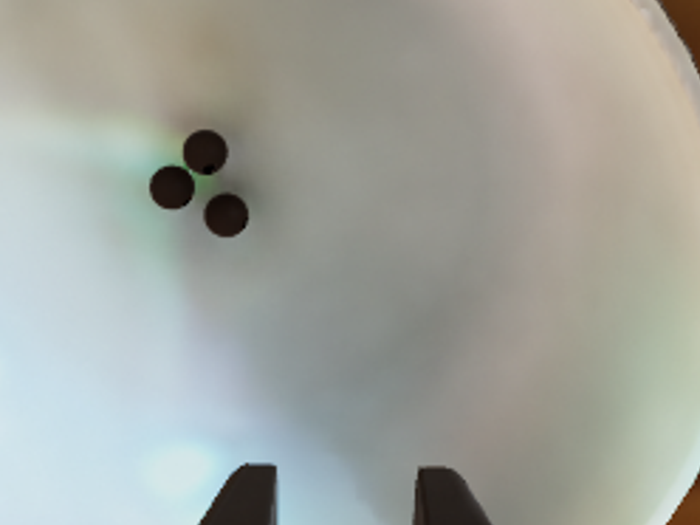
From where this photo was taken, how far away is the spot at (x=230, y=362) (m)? Its depth is about 0.182 m.
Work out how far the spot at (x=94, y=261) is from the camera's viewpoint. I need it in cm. Approximately 17.8 cm.
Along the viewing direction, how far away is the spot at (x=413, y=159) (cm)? Maybe 16.9 cm.
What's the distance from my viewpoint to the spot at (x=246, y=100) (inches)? Approximately 6.6 in.
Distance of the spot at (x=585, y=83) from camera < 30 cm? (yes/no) yes
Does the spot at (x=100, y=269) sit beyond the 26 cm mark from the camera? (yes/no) no
